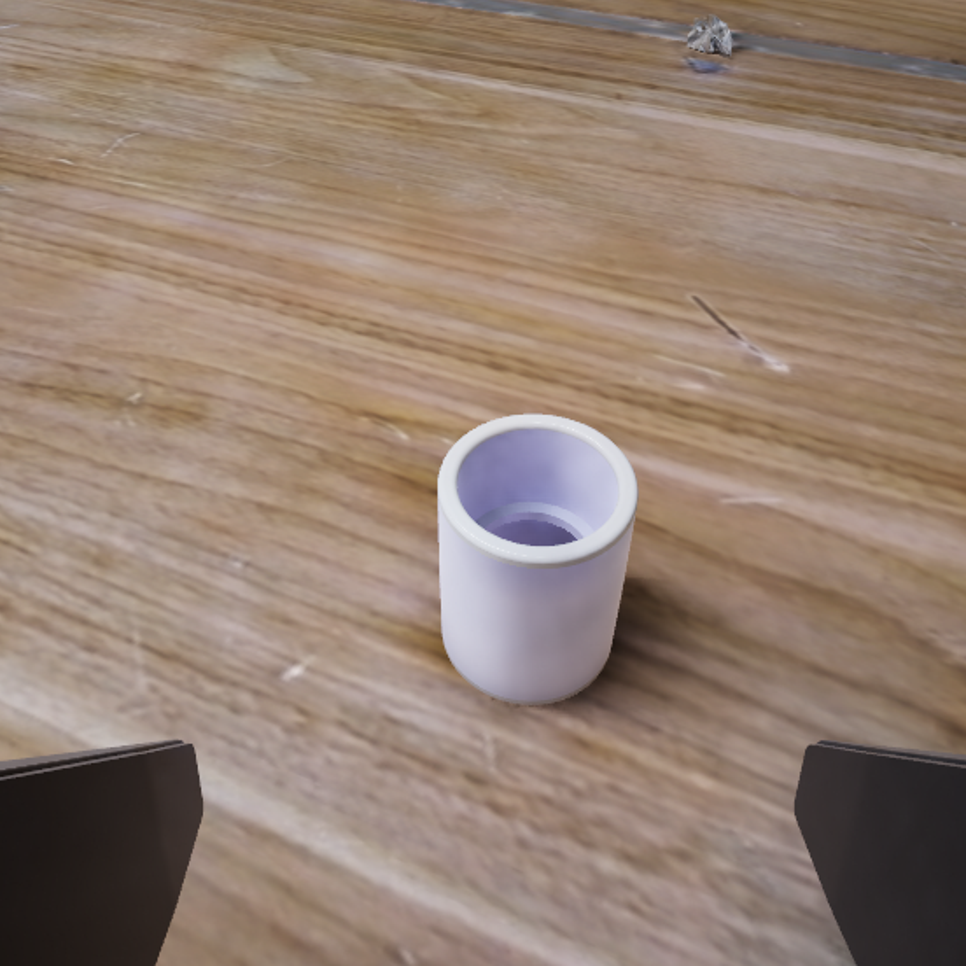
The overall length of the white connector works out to 5 centimetres.
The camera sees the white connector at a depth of 18 centimetres.
